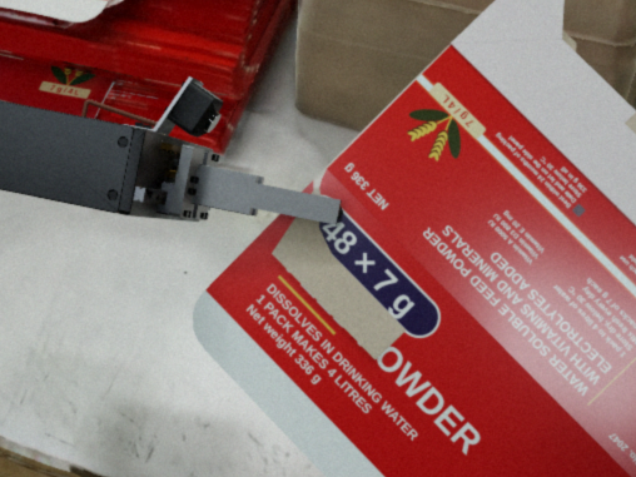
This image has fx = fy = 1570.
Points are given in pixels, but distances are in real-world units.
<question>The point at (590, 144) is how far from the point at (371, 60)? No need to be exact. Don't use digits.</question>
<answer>twenty-eight centimetres</answer>
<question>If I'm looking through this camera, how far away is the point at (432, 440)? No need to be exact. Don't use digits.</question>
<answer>eighty-two centimetres</answer>
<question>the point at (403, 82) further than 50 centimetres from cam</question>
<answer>yes</answer>
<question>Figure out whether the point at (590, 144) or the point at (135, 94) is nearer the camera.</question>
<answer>the point at (590, 144)</answer>
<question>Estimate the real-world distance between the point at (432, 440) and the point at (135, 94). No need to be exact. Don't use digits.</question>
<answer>forty-two centimetres</answer>
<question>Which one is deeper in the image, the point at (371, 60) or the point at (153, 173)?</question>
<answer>the point at (371, 60)</answer>
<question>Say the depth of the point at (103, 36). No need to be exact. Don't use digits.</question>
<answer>one hundred eleven centimetres</answer>
